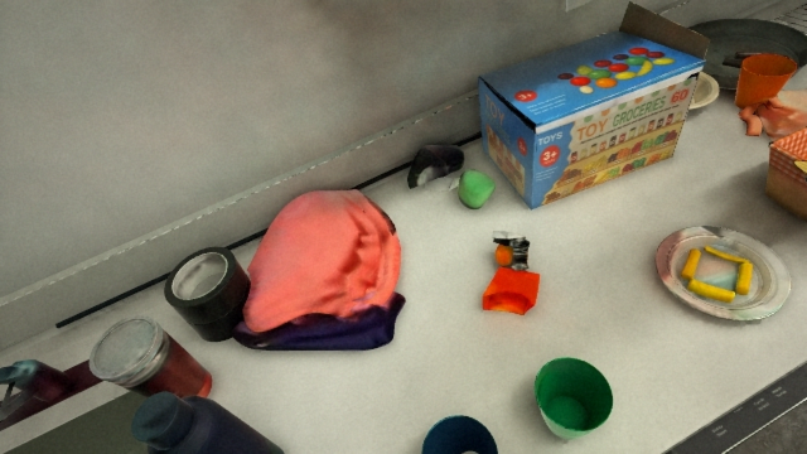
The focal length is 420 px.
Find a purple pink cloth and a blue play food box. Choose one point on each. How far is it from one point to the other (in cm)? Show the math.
Purple pink cloth: pixel (348, 329), depth: about 62.8 cm
Blue play food box: pixel (545, 112), depth: about 63.2 cm
Difference in the image plane: about 43.5 cm
Depth difference = 63.2 - 62.8 = 0.4 cm
Straight-line distance = sqrt(difference in the image plane^2 + depth difference^2) = sqrt(43.5^2 + 0.4^2) = 43.5 cm
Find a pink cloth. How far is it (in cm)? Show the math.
Position in the image: (322, 266)
Opposite edges: (247, 268), (399, 241)
Apparent span = sqrt((399 - 247)^2 + (268 - 241)^2) = 154 px
True span: about 26.2 cm
Depth = focal length * true span / apparent span = 420 * 26.2 / 154 = 71.5 cm
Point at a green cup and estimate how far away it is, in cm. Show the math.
Position in the image: (583, 390)
Opposite edges: (541, 411), (606, 378)
Apparent span = sqrt((606 - 541)^2 + (411 - 378)^2) = 73 px
True span: about 8.2 cm
Depth = focal length * true span / apparent span = 420 * 8.2 / 73 = 47.2 cm
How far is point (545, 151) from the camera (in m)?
0.660
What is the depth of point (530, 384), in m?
0.551
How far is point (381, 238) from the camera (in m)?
0.748
